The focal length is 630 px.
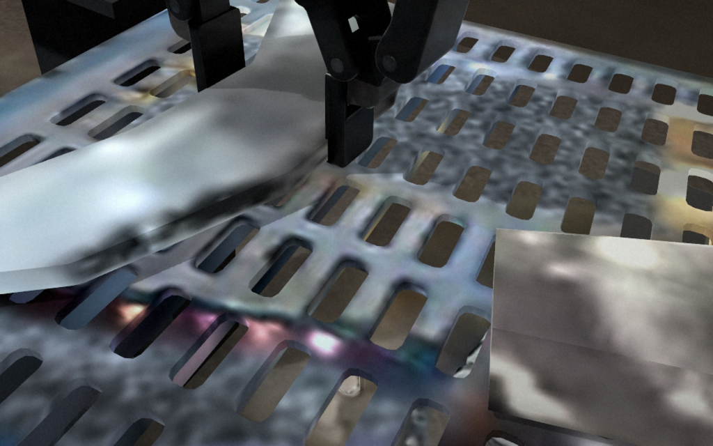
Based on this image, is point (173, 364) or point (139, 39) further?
point (139, 39)

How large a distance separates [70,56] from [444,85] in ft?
1.485

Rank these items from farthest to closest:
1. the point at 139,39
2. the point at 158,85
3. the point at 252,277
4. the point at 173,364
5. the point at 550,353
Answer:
the point at 139,39 > the point at 158,85 > the point at 252,277 > the point at 173,364 > the point at 550,353

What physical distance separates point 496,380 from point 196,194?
107mm

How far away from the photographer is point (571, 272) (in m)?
0.152

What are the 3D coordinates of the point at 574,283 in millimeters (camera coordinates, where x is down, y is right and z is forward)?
(14, 51, 149)

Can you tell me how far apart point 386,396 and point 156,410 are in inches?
2.22

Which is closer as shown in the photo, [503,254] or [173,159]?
[503,254]

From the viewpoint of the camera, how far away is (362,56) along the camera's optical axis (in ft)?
0.646

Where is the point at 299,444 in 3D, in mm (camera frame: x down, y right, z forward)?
(52, -13, 149)

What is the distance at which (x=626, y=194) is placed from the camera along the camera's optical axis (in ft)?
0.746

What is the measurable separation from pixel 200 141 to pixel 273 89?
42 mm

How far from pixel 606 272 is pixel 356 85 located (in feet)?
0.320

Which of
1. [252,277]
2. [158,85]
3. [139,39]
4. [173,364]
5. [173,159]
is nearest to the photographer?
[173,364]

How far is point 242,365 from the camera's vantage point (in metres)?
0.165

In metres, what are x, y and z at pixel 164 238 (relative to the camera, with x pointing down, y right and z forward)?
(0.005, -0.057, 0.190)

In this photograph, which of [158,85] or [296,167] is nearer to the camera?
[296,167]

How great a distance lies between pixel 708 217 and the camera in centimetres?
21.9

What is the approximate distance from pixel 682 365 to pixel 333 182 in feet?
0.419

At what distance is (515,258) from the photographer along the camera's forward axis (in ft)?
0.507

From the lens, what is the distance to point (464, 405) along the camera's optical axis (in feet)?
0.520

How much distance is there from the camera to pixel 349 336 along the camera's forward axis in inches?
6.84

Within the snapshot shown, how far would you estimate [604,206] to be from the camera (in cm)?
22.2
